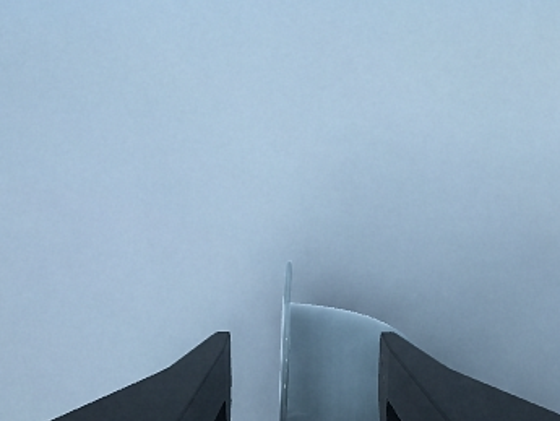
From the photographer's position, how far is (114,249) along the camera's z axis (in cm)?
29.8

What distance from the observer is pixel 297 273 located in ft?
0.902

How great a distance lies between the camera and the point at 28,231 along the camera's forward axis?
309 mm

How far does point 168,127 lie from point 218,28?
33 millimetres

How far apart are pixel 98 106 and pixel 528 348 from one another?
0.138m

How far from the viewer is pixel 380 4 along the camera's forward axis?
25.0cm

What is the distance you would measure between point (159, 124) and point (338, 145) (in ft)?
0.178

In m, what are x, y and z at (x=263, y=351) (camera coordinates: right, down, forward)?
(-0.005, 0.040, 0.284)

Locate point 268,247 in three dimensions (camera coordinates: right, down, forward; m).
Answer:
(-0.003, 0.010, 0.277)

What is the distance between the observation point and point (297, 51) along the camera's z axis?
10.29 inches

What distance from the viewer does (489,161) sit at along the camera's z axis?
0.811 feet

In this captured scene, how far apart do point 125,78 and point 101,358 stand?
0.285 ft

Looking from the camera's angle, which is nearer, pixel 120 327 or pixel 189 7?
pixel 189 7

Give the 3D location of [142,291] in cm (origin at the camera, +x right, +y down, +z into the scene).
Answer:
(-4.1, 2.4, 29.7)

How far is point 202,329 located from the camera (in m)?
0.291

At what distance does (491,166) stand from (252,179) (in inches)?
2.61

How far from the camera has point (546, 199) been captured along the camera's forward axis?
244mm

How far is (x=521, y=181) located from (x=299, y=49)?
0.067 m

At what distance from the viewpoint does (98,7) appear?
283 millimetres
